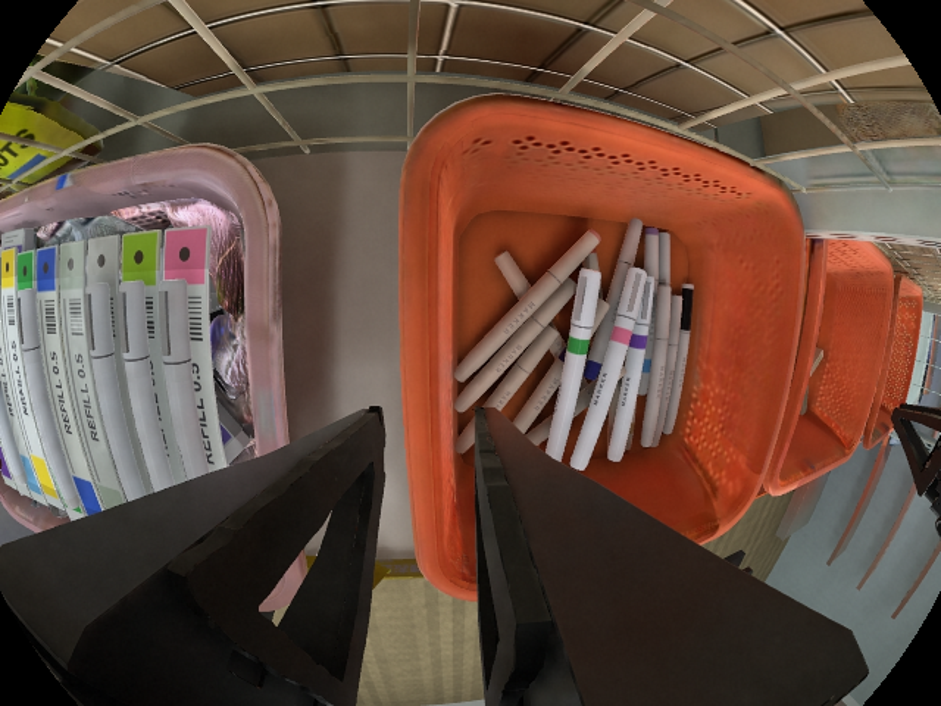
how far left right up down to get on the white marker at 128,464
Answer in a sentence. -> The planar move that aligns the end effector with the white marker at 128,464 is 6.5 inches left and 2.0 inches down.
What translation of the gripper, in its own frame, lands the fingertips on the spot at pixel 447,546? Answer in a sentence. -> In gripper coordinates, the offset from the fingertips to the spot at pixel 447,546 is 0.1 inches left, 4.6 inches down and 1.7 inches forward.
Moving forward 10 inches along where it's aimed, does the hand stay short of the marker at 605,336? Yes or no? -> no
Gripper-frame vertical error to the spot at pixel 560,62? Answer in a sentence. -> In the gripper frame, the vertical correction needed to align with the spot at pixel 560,62 is 5.4 inches up.
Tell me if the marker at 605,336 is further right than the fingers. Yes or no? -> yes
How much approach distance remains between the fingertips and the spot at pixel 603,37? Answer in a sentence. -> Counting only the direction the gripper points, the spot at pixel 603,37 is ahead of the jaw tips by 4.4 inches.
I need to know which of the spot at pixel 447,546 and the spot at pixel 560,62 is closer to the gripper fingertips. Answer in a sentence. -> Relative to the fingertips, the closer of the spot at pixel 447,546 and the spot at pixel 560,62 is the spot at pixel 447,546.
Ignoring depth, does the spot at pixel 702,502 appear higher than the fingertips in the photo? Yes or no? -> No.
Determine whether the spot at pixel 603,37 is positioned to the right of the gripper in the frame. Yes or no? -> yes
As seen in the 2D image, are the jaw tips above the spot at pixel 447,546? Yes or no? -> Yes.
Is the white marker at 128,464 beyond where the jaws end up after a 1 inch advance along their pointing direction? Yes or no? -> no
